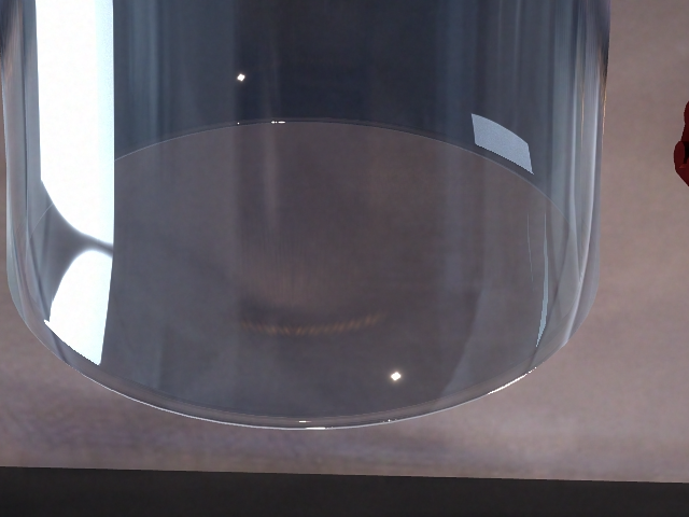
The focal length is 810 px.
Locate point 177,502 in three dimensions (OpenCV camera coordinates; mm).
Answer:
(-5, 7, 23)

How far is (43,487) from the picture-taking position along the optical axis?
2.3cm

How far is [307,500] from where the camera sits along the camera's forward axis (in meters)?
0.023

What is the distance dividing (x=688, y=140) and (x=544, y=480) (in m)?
0.083

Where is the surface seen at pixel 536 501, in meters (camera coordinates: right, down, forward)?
(0.006, 0.007, 0.024)

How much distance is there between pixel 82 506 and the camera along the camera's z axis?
23mm

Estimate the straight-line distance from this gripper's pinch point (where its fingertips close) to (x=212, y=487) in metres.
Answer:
0.088

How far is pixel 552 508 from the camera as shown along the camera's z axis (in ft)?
0.077

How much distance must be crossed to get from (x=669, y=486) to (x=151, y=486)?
0.050 feet

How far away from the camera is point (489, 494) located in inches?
0.93

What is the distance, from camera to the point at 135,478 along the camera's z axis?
0.078 ft

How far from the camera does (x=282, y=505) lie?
0.91 inches

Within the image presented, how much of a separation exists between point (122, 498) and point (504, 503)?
11 mm

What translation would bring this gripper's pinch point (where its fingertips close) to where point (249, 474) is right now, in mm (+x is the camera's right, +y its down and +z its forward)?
(-2, 34, -80)

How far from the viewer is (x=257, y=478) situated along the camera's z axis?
0.078ft

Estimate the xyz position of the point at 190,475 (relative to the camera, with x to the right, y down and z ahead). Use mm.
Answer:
(-5, 6, 24)

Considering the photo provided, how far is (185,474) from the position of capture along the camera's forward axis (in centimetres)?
2.4
